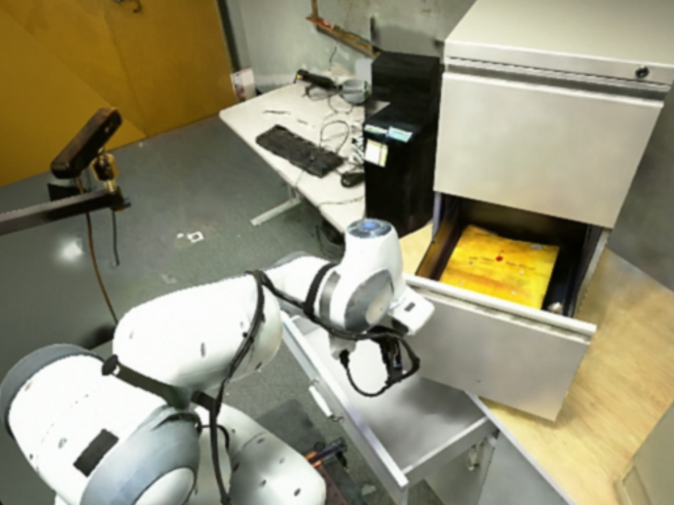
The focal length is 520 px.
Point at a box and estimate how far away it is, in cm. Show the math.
Location: (415, 73)
Endpoints: (371, 75), (438, 83)
Size in the image = sqrt((438 - 371)^2 + (83 - 75)^2) = 67 px
True size ≈ 21.1 cm
Depth = focal length * true size / size in the image = 520 * 21.1 / 67 = 163.8 cm
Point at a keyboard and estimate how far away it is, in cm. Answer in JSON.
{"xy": [283, 144], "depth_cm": 229.8}
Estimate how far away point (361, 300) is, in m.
0.73
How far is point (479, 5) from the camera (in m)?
1.05
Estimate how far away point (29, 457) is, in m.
0.46
